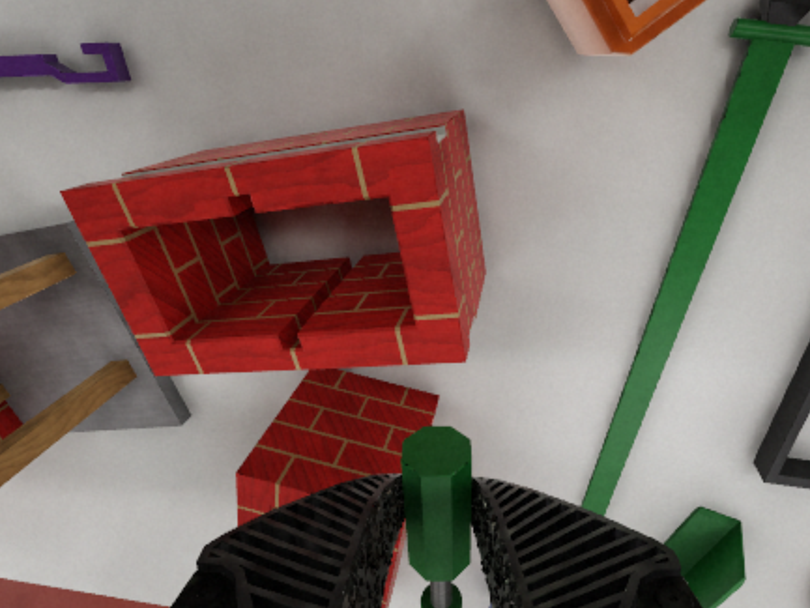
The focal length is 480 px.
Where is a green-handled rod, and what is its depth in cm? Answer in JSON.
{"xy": [429, 541], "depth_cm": 11.3}
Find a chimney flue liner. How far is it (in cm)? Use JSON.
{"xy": [584, 2], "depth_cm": 9.7}
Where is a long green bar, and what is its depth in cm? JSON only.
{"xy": [713, 201], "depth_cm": 18.8}
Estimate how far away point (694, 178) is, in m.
0.19
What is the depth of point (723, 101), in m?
0.18
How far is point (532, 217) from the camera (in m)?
0.21
